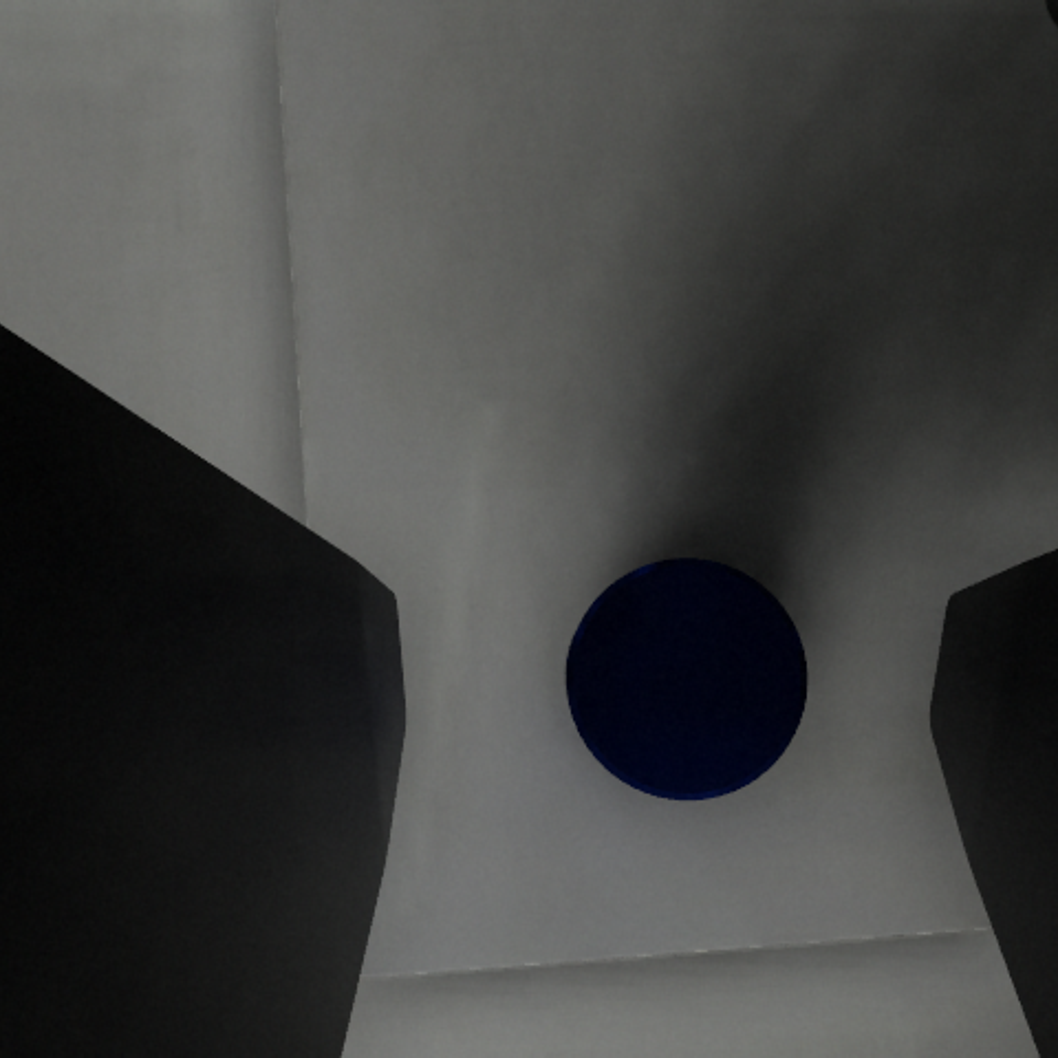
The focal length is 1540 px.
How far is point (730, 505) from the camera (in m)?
0.137
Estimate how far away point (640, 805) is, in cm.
13.4
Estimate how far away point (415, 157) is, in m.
0.140
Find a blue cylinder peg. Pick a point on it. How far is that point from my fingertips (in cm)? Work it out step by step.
Where the fingertips would meet: at (670, 652), depth ≈ 10.9 cm
Blue cylinder peg: at (666, 653), depth ≈ 10.0 cm
Ahead = object depth - fingertip depth = 10.0 - 10.9 = -0.9 cm
Right of the fingertips ≈ -0.1 cm
Down from the fingertips ≈ -0.1 cm
Straight-line distance = √(ahead² + right² + down²) = √((-0.9)² + (-0.1)² + (-0.1)²) = 0.9 cm
